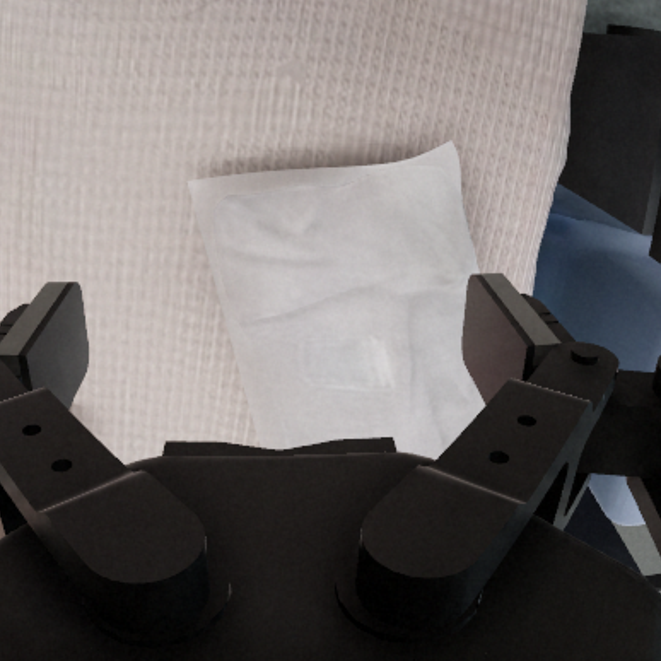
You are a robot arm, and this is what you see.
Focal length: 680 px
Of the spot at (224, 487) and the spot at (340, 656), the one sitting further away is the spot at (224, 487).
In the real scene, the spot at (504, 463) and the spot at (224, 487) are separated by 1.3 inches, point to point.
Looking through the camera, the spot at (209, 579) is about 2.6 inches away.
The distance of the spot at (60, 337) from the spot at (209, 579) is about 3.0 inches.
The range from the camera to the spot at (567, 463) is 3.4 inches.
The distance of the spot at (340, 656) from the spot at (581, 436) is about 1.9 inches.
In this photo, of the spot at (581, 436) and the spot at (60, 337), the more distant one is the spot at (60, 337).
The camera sees the spot at (504, 463) at a depth of 3.0 inches.
